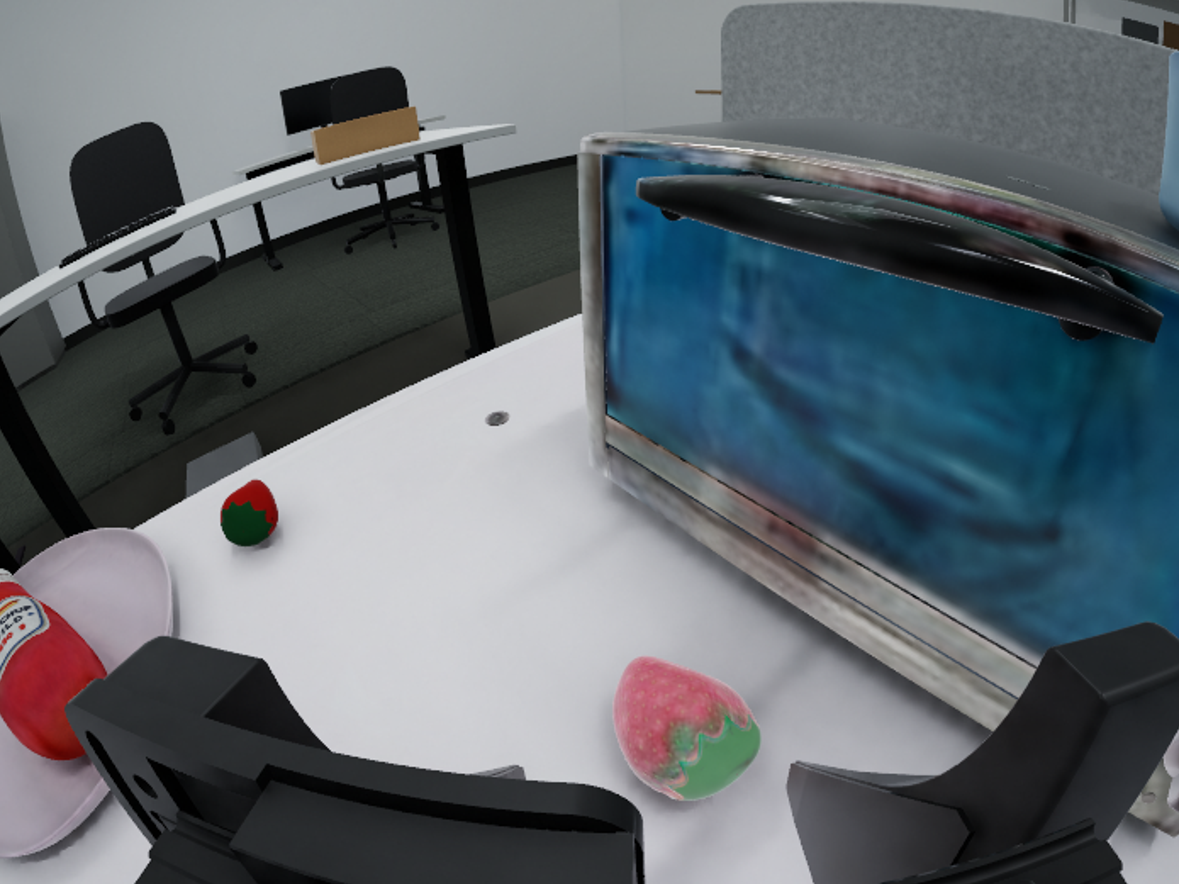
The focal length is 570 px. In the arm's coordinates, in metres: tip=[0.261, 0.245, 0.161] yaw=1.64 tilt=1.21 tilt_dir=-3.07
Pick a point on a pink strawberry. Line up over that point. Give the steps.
Pink strawberry: pixel (708, 749)
Spot straight below the gripper: (662, 839)
Gap right in the image ≈ 0.017 m
Gap up in the image ≈ 0.022 m
Image right, in the arm's axes = (cos(yaw), sin(yaw)) = (cos(1.64), sin(1.64)) = (-0.069, 0.998)
Image up, in the arm's axes = (-sin(yaw), cos(yaw)) = (-0.998, -0.069)
Move = gap right × image right + gap up × image up = 0.017 × (-0.069, 0.998) + 0.022 × (-0.998, -0.069) = (-0.023, 0.015) m
New position = tip + move = (0.261, 0.245) + (-0.023, 0.015) = (0.238, 0.260) m
Length of the move = √((-0.023)² + 0.015²) = 0.027 m
Lined up before moving (within 0.02 m)? 0.027 ≥ 0.02, so no
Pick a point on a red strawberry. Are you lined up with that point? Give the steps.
Red strawberry: pixel (245, 516)
Spot straight below the gripper: (662, 839)
Gap right in the image ≈ -0.257 m
Gap up in the image ≈ 0.153 m
Image right, in the arm's axes = (cos(yaw), sin(yaw)) = (cos(1.64), sin(1.64)) = (-0.069, 0.998)
Image up, in the arm's axes = (-sin(yaw), cos(yaw)) = (-0.998, -0.069)
Move = gap right × image right + gap up × image up = -0.257 × (-0.069, 0.998) + 0.153 × (-0.998, -0.069) = (-0.135, -0.267) m
New position = tip + move = (0.261, 0.245) + (-0.135, -0.267) = (0.126, -0.022) m
Length of the move = √((-0.135)² + (-0.267)²) = 0.299 m
Lined up (within 0.02 m)? 0.299 ≥ 0.02, so no
